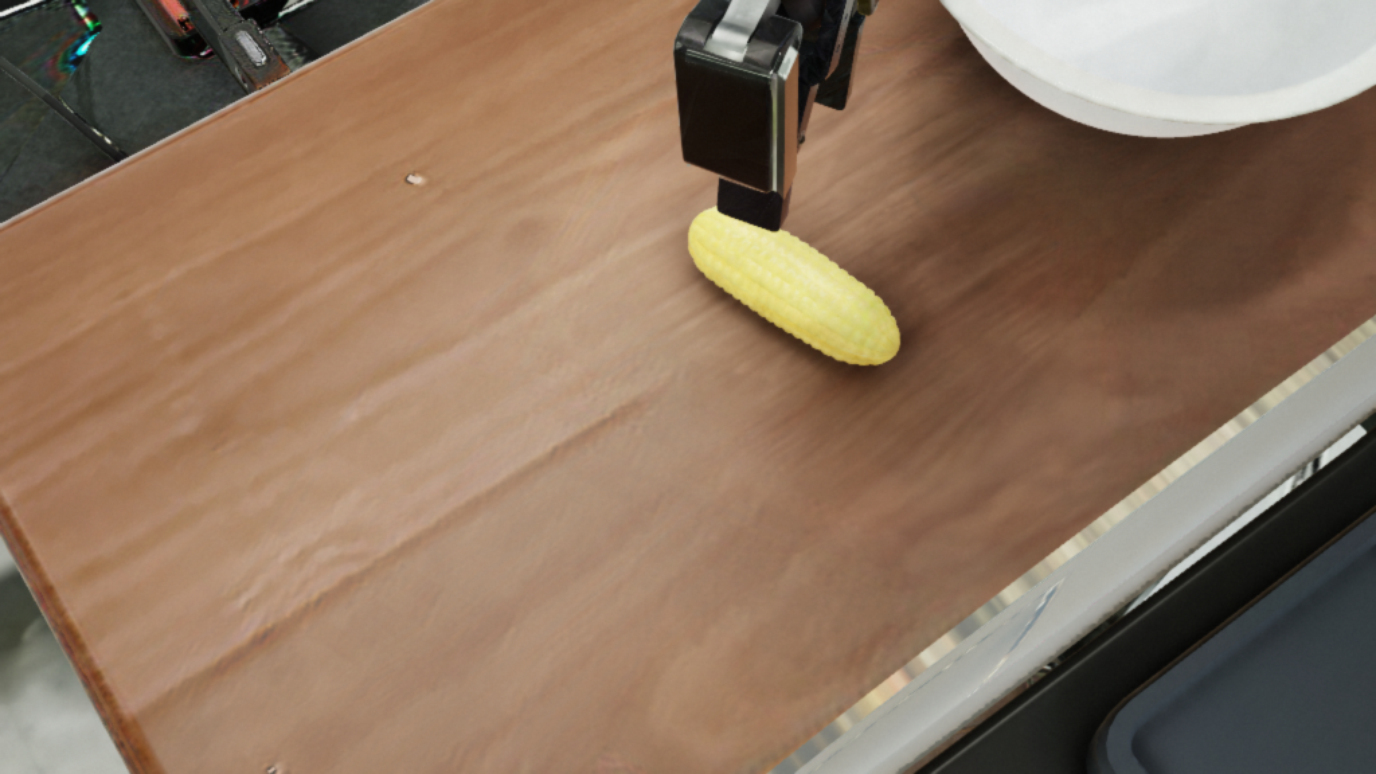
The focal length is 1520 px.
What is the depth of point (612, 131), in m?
0.60
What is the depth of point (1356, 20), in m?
0.58
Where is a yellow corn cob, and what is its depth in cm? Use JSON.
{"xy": [805, 309], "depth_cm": 53.6}
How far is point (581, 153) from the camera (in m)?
0.60
